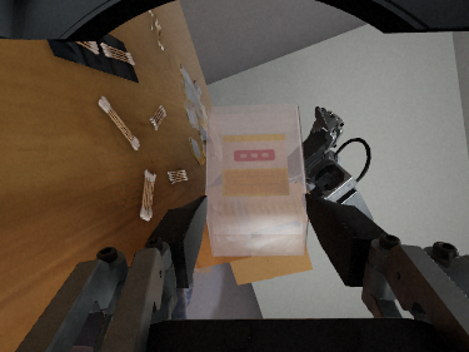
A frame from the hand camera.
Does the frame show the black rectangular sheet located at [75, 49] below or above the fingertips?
above

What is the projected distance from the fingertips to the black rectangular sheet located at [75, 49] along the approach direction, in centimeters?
12.8 centimeters

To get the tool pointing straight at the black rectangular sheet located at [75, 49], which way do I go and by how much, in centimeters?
18.3 centimeters left, 11.4 centimeters up

